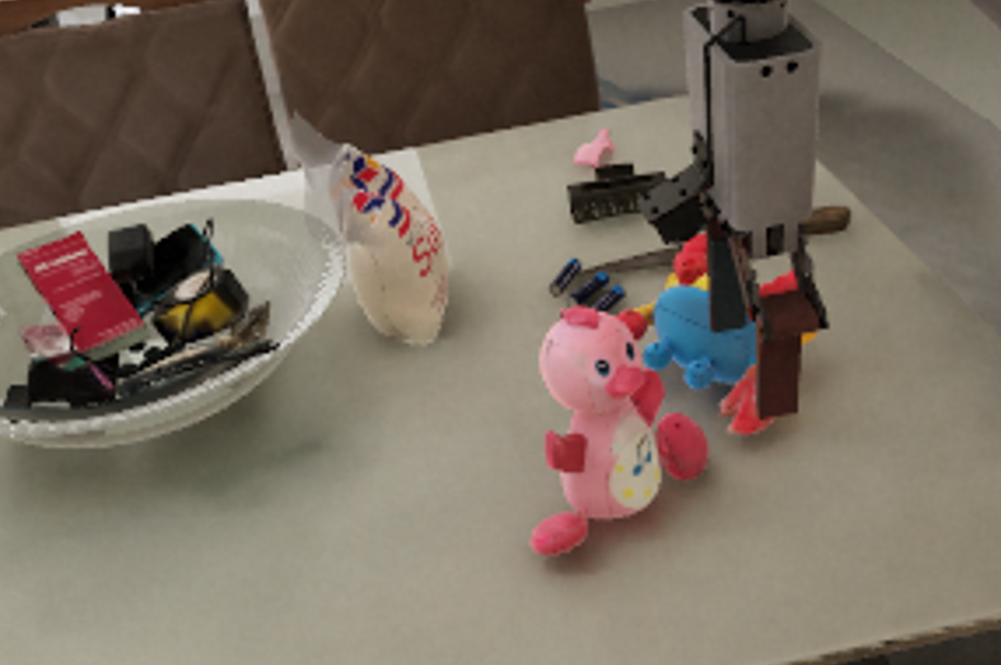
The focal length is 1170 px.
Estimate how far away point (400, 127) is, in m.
1.598
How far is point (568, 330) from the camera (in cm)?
73.7
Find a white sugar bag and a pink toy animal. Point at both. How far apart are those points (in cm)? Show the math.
White sugar bag: pixel (386, 211), depth ≈ 99.0 cm
Pink toy animal: pixel (610, 435), depth ≈ 76.1 cm
Difference in the image plane ≈ 25.8 cm
Depth difference = 99.0 − 76.1 = 22.9 cm
Total distance = √(difference in the image plane² + depth difference²) = √(25.8² + 22.9²) = 34.5 cm
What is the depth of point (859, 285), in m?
1.018
